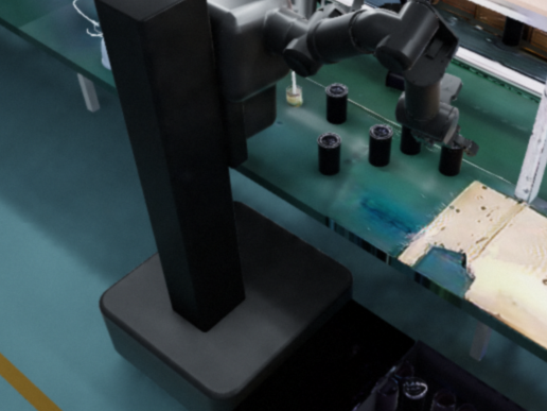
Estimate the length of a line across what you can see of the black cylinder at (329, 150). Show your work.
Actual size ≈ 11.6 cm
Edges: (329, 132), (329, 176)
Size in pixels = 176 - 132 = 44 px
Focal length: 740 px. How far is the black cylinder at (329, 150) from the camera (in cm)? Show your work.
Depth = focal length × actual size / size in pixels = 740 × 11.6 / 44 = 195.1 cm
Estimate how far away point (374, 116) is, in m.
2.165
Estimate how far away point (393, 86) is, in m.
2.220
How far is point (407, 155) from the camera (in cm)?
205.2
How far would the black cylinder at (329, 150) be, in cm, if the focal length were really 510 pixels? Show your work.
Depth = focal length × actual size / size in pixels = 510 × 11.6 / 44 = 134.5 cm
